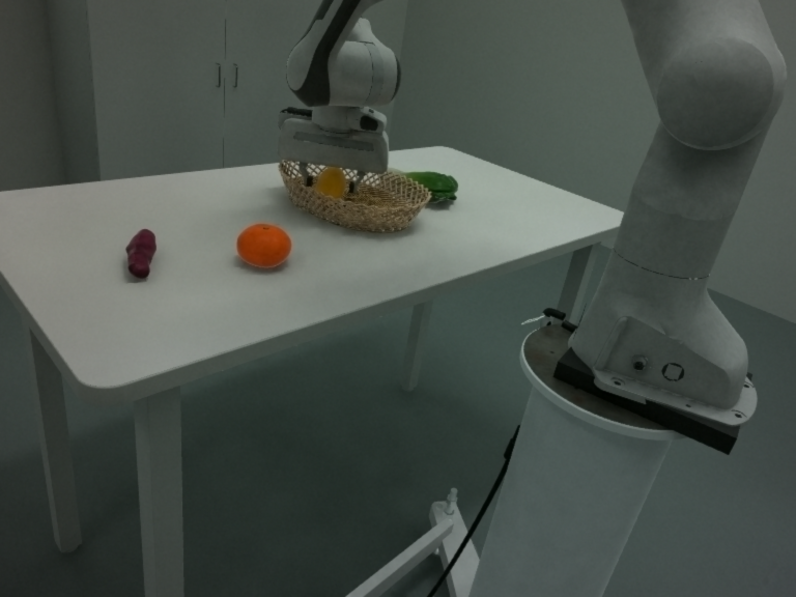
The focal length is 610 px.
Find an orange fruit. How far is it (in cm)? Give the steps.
Location: (255, 240)
Endpoints: (236, 245), (292, 245)
Size in the image = 292 - 236 = 56 px
True size: about 7.7 cm
Distance from the camera = focal length * true size / size in the image = 610 * 7.7 / 56 = 83.9 cm
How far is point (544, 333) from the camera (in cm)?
85.0
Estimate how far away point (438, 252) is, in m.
1.024
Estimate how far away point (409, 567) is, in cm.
123.5
